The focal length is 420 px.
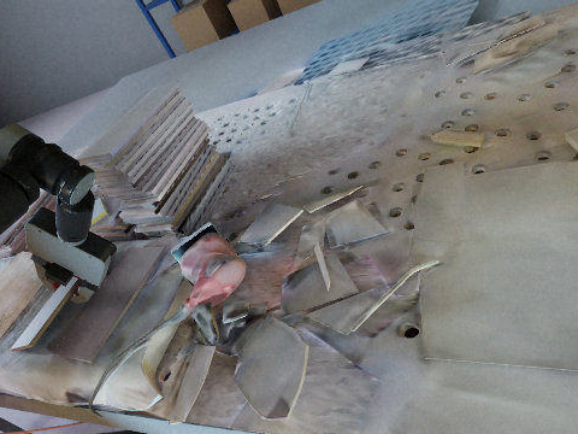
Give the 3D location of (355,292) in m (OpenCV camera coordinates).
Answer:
(0.106, 0.120, 0.670)

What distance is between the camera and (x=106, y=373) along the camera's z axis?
28.33 inches

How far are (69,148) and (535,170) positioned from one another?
6.587ft

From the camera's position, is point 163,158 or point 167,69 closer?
point 163,158

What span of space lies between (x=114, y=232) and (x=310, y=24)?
4.277 feet

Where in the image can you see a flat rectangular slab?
(46, 316)

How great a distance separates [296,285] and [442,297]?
9.42 inches

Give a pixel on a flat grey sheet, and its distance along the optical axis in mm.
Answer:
(301, 295), 710 mm

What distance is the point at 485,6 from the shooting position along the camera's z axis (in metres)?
1.268

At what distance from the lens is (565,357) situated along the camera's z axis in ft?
1.637

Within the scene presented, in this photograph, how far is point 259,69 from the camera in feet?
5.617

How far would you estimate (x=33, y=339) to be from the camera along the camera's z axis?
0.817 m

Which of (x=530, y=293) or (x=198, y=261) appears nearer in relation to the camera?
(x=530, y=293)

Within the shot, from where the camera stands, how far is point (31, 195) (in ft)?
1.764

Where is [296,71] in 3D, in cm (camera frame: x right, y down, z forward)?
(2.8, -52.7, 152.4)

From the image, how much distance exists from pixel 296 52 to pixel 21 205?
1367 millimetres

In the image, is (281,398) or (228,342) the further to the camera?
(228,342)

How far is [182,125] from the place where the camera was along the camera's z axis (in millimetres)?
1024

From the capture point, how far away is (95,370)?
74.5 centimetres
